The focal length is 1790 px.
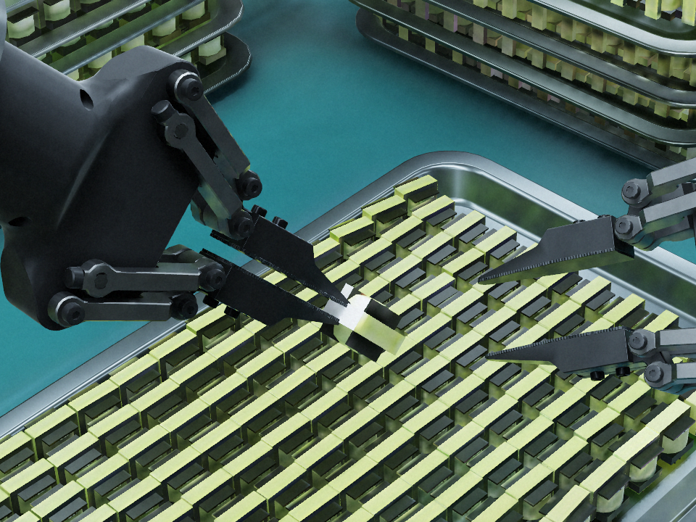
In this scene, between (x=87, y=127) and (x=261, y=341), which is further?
(x=261, y=341)

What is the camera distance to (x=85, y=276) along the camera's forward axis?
545mm

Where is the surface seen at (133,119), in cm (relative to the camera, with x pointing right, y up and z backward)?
(-6.5, 4.3, -54.6)

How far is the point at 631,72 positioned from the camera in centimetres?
95.2

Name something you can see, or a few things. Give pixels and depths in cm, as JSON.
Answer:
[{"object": "component", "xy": [370, 330], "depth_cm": 62.6}]

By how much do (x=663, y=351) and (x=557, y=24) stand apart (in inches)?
15.70

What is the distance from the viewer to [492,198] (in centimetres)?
97.6

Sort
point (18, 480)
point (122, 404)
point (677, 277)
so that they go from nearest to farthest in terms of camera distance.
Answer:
point (18, 480) → point (122, 404) → point (677, 277)

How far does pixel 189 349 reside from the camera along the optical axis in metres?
0.863

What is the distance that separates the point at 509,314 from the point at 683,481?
121 millimetres

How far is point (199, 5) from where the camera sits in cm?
105.6

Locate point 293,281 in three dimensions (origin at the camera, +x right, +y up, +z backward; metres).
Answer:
(-0.028, -0.010, -0.903)

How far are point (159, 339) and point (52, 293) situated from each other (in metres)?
0.326

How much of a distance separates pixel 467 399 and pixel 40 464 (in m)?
0.198

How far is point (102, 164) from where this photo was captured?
545mm

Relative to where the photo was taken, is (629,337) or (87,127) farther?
(629,337)

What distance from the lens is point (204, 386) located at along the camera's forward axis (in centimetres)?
84.5

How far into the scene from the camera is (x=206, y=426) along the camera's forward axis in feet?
2.735
